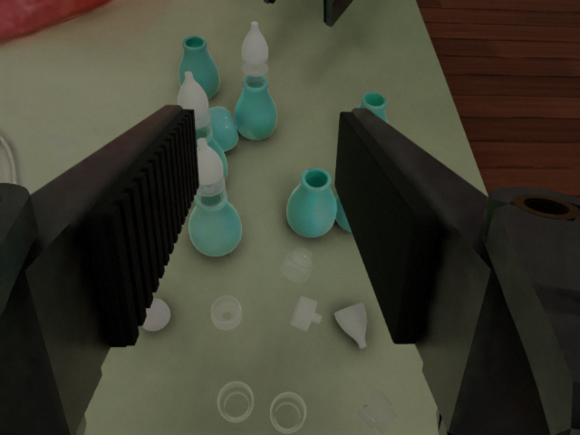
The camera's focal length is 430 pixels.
How wide do my fingers need to spread to hold the teal pear-shaped container at [320, 207]? Around 3.4 cm
The teal pear-shaped container at [320, 207] — how long is it? Around 5.2 cm
